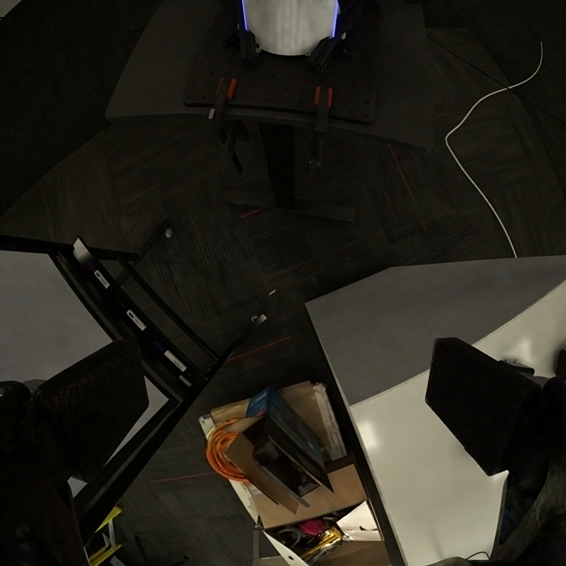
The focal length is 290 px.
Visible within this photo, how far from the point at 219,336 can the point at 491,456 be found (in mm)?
1374

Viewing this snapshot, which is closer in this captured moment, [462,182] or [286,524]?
[286,524]

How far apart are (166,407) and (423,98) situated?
835 mm

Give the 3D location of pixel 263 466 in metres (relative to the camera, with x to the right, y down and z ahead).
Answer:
(-0.057, 0.530, 0.707)

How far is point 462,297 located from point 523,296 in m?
0.130

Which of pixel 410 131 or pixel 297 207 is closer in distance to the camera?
pixel 410 131

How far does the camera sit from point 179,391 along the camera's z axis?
713 mm

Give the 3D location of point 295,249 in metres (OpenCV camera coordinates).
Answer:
(0.058, -0.158, 1.326)

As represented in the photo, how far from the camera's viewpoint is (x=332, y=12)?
28.8cm

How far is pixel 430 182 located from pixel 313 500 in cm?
156.4

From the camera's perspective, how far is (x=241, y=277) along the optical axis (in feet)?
4.390

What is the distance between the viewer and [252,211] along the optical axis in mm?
1327

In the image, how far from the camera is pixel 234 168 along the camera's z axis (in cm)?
132.2

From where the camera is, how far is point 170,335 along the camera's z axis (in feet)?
4.458

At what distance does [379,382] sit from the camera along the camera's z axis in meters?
0.291

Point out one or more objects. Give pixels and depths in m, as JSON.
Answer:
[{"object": "carton", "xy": [256, 451], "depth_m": 0.763}]

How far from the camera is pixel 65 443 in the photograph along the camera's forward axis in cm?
3.7

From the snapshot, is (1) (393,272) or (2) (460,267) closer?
(2) (460,267)
